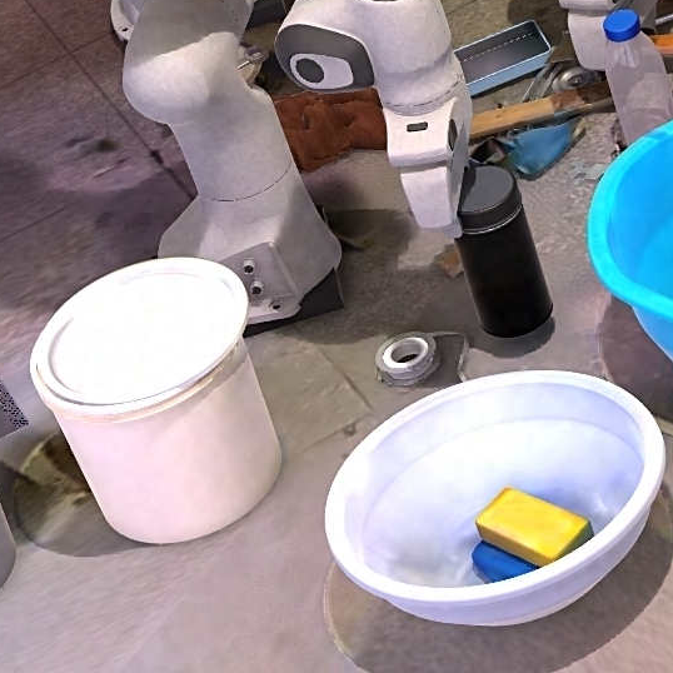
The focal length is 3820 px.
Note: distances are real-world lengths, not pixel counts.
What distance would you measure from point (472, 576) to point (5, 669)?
49.4 centimetres

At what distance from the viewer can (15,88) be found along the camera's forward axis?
4.74 m

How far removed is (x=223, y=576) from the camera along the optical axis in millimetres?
3907

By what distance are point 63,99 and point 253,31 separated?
0.25 meters

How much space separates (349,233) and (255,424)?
421 mm

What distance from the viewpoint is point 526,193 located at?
4.27 meters

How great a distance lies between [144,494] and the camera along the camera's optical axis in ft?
12.88

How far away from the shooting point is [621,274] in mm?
3816

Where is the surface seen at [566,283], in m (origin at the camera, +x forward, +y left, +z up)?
(4.120, -0.247, 0.057)

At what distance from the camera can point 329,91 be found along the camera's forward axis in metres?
3.85

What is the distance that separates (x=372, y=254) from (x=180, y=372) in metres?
0.46

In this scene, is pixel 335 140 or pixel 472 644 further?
pixel 335 140

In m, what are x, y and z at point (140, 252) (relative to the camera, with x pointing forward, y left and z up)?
(4.391, 0.225, 0.097)

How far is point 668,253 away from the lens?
13.122 ft

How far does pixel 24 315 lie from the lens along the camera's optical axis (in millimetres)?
4361

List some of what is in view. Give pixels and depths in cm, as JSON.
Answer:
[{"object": "white round lid", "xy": [123, 324], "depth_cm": 395.6}, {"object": "pail", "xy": [177, 480], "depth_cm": 391.2}, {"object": "white plastic bowl", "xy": [388, 509], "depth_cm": 383.7}]

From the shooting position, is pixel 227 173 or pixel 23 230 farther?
pixel 23 230

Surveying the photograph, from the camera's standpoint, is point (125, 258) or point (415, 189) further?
point (125, 258)
